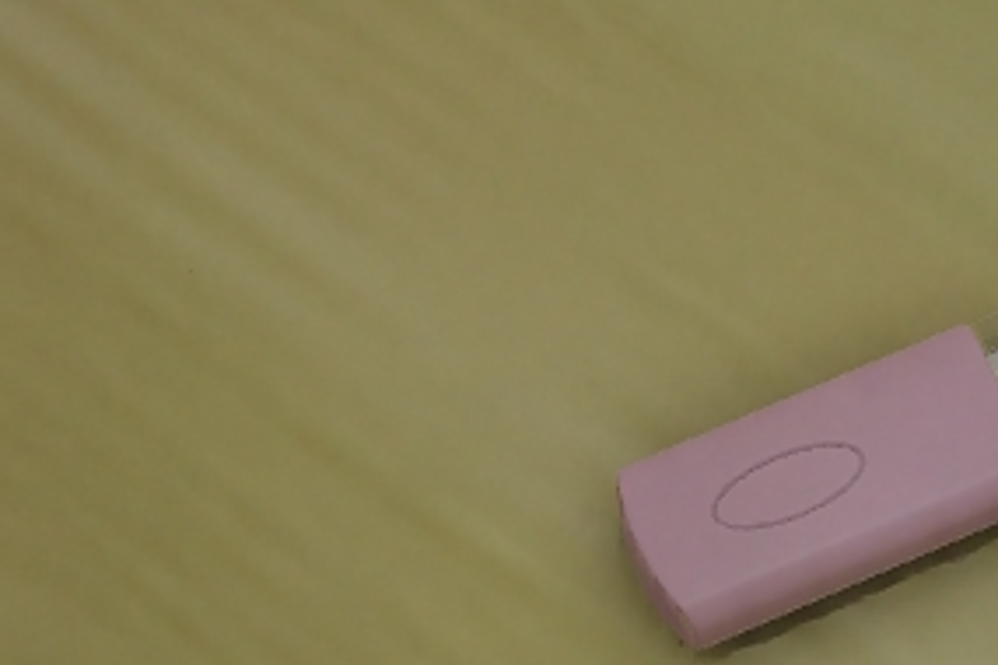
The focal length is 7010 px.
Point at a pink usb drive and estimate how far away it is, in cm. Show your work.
Location: (824, 484)
Edges: (788, 399), (864, 576)
Size in the image = sqrt((864 - 788)^2 + (576 - 399)^2) = 193 px
Physical size: about 2.0 cm
Distance from the camera = focal length * physical size / size in the image = 7010 * 2.0 / 193 = 72.6 cm
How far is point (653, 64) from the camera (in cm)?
73.0
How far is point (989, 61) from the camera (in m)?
0.73
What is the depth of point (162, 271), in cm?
71.9
